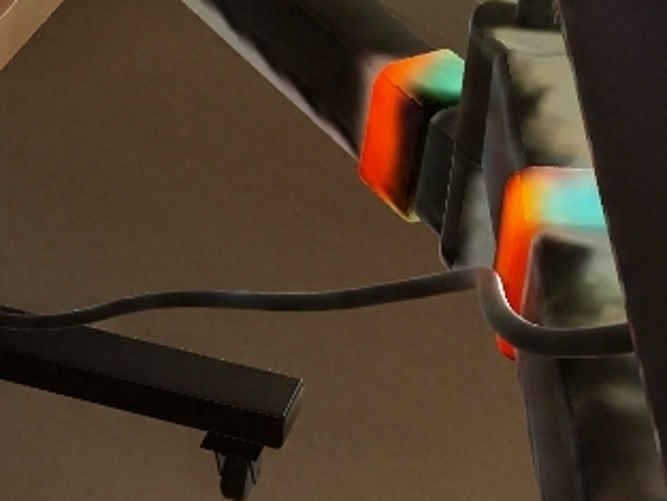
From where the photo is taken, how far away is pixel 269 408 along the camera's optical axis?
1.777m

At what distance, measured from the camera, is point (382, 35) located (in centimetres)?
47.2

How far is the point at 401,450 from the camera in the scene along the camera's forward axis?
6.527 feet

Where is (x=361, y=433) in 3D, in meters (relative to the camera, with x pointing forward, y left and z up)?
(2.004, -0.025, -0.165)

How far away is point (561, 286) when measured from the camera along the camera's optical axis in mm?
358

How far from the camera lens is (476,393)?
2078mm

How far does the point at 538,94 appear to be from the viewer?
0.408m

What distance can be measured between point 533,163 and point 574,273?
33mm

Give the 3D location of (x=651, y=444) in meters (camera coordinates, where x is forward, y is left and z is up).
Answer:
(0.328, -0.046, -0.028)

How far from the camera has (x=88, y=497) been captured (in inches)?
74.18

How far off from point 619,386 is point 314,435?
166.3cm

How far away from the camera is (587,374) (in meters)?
0.340

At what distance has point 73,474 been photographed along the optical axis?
190.9cm

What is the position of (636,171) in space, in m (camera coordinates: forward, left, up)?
(0.198, -0.027, 0.007)
